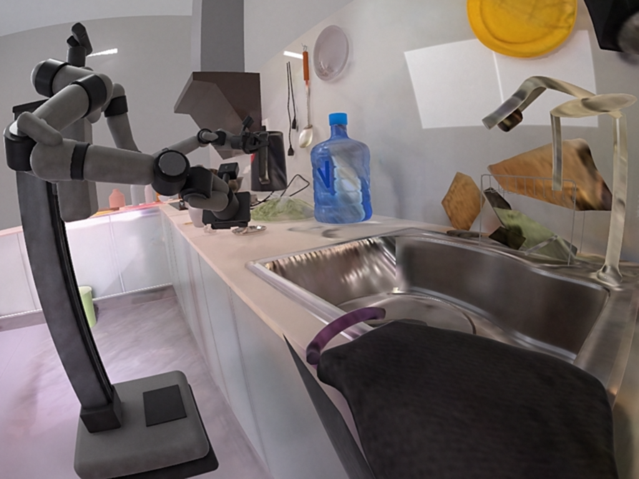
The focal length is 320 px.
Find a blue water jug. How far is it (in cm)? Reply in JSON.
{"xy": [350, 191], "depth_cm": 89.9}
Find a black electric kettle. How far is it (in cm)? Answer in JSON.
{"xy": [271, 176], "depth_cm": 123.1}
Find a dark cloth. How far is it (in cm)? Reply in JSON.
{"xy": [540, 425], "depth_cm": 13.7}
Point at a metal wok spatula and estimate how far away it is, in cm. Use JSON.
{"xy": [304, 140], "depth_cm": 131.7}
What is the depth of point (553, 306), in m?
0.417
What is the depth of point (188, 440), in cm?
77.9
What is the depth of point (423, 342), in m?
0.253
